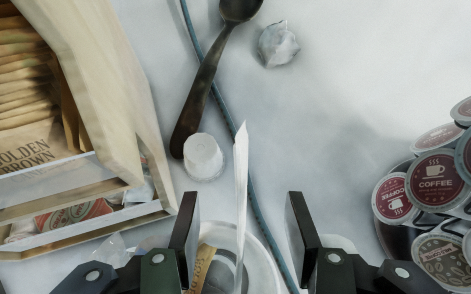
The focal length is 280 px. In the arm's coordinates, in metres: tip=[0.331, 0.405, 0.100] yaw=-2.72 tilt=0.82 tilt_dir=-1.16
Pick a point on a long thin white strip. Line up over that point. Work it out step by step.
Long thin white strip: pixel (243, 143)
Where the gripper would land: (241, 212)
Gap right in the image ≈ 0.000 m
Gap up in the image ≈ 0.026 m
Image right, in the arm's axes = (cos(yaw), sin(yaw)) = (cos(-2.72), sin(-2.72)) = (-0.912, -0.409)
Image up, in the arm's axes = (-sin(yaw), cos(yaw)) = (0.409, -0.912)
Move = gap right * image right + gap up * image up = 0.000 * (-0.912, -0.409) + 0.026 * (0.409, -0.912) = (0.011, -0.024) m
Target = tip + move = (0.331, 0.405) + (0.011, -0.024) = (0.342, 0.381) m
Distance to move = sqrt(0.011^2 + (-0.024)^2) = 0.026 m
Lined up before moving (within 0.02 m)? 0.026 >= 0.02, so no
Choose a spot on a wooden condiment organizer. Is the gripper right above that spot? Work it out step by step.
Wooden condiment organizer: pixel (91, 30)
Where the gripper would land: (241, 212)
Gap right in the image ≈ -0.089 m
Gap up in the image ≈ 0.100 m
Image right, in the arm's axes = (cos(yaw), sin(yaw)) = (cos(-2.72), sin(-2.72)) = (-0.912, -0.409)
Image up, in the arm's axes = (-sin(yaw), cos(yaw)) = (0.409, -0.912)
Move = gap right * image right + gap up * image up = -0.089 * (-0.912, -0.409) + 0.100 * (0.409, -0.912) = (0.122, -0.055) m
Target = tip + move = (0.331, 0.405) + (0.122, -0.055) = (0.453, 0.350) m
Distance to move = sqrt(0.122^2 + (-0.055)^2) = 0.134 m
Lined up (within 0.02 m)? 0.134 >= 0.02, so no
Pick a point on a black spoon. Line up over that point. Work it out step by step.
Black spoon: pixel (198, 92)
Where the gripper would land: (241, 212)
Gap right in the image ≈ -0.046 m
Gap up in the image ≈ 0.160 m
Image right, in the arm's axes = (cos(yaw), sin(yaw)) = (cos(-2.72), sin(-2.72)) = (-0.912, -0.409)
Image up, in the arm's axes = (-sin(yaw), cos(yaw)) = (0.409, -0.912)
Move = gap right * image right + gap up * image up = -0.046 * (-0.912, -0.409) + 0.160 * (0.409, -0.912) = (0.107, -0.127) m
Target = tip + move = (0.331, 0.405) + (0.107, -0.127) = (0.438, 0.278) m
Distance to move = sqrt(0.107^2 + (-0.127)^2) = 0.166 m
Lined up before moving (within 0.02 m)? 0.166 >= 0.02, so no
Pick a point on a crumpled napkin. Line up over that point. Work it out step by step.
Crumpled napkin: pixel (277, 47)
Where the gripper would land: (241, 212)
Gap right in the image ≈ 0.052 m
Gap up in the image ≈ 0.229 m
Image right, in the arm's axes = (cos(yaw), sin(yaw)) = (cos(-2.72), sin(-2.72)) = (-0.912, -0.409)
Image up, in the arm's axes = (-sin(yaw), cos(yaw)) = (0.409, -0.912)
Move = gap right * image right + gap up * image up = 0.052 * (-0.912, -0.409) + 0.229 * (0.409, -0.912) = (0.046, -0.230) m
Target = tip + move = (0.331, 0.405) + (0.046, -0.230) = (0.377, 0.175) m
Distance to move = sqrt(0.046^2 + (-0.230)^2) = 0.235 m
Lined up before moving (within 0.02 m)? 0.235 >= 0.02, so no
